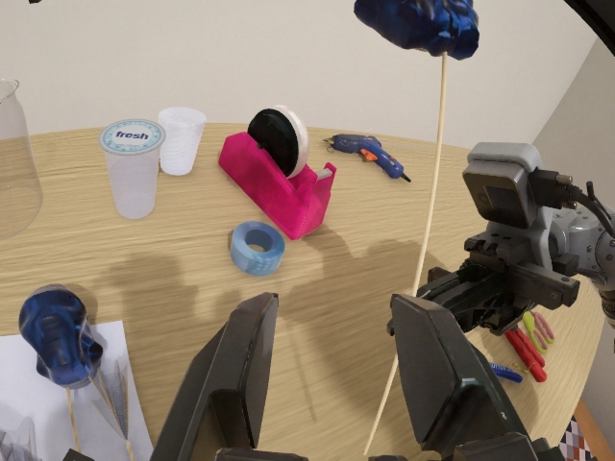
I need to know: is the pink tape dispenser near column 247, row 167 over 24 inches from the camera?
Answer: No.
What is the direct line distance between the dark blue artificial flower near column 451, row 32 and the sealed plastic cup near column 127, row 145? Answer in inches.
Answer: 10.7 inches.
Would the dark blue artificial flower near column 451, row 32 be more than 2.1 inches from the camera in this shot?
Answer: Yes.
depth of the white cup near column 179, row 125
Answer in inches.
Answer: 12.6 inches.
Next, the distance between the white cup near column 179, row 125 and the pink tape dispenser near column 247, row 167. Answer in inches.
Answer: 4.1 inches.
How far away from the viewer does the sealed plastic cup near column 127, row 145 sit? Answer in inches.
Answer: 9.6 inches.
How far does pixel column 63, row 332 lie from the point of view of this shot? Answer in inches.
Answer: 5.8 inches.
Find the depth of pixel column 539, row 210. Answer in inches.
Answer: 5.7 inches.
